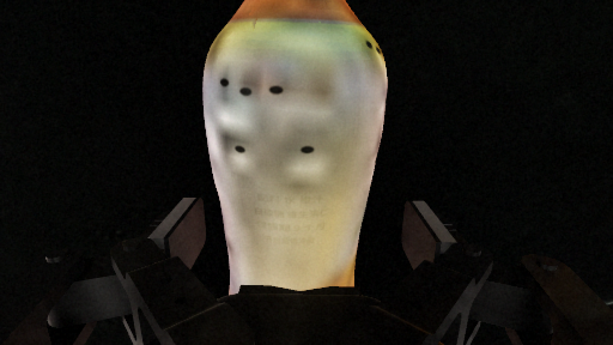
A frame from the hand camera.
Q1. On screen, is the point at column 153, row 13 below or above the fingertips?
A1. The point at column 153, row 13 appears above the fingertips in the camera image.

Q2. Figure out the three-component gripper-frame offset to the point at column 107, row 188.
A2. The three-part move needed to put the fingertips on the point at column 107, row 188 is 0.104 m to the left, 0.000 m up and 0.029 m forward.

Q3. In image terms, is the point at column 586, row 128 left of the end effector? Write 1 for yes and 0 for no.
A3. 0

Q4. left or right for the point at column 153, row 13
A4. The lateral correction needed for the point at column 153, row 13 is to the left.

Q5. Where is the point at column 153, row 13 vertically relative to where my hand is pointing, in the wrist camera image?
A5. The TCP, moving up or down in the tool frame to center on the point at column 153, row 13, needs to go 0.084 m up.

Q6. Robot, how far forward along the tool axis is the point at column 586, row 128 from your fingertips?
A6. The remaining forward travel before the fingers are even with the point at column 586, row 128 is 0.028 m.

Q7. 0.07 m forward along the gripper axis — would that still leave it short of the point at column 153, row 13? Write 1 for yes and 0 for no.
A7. 0

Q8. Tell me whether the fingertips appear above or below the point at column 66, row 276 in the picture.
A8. In the picture, the fingertips are above the point at column 66, row 276.

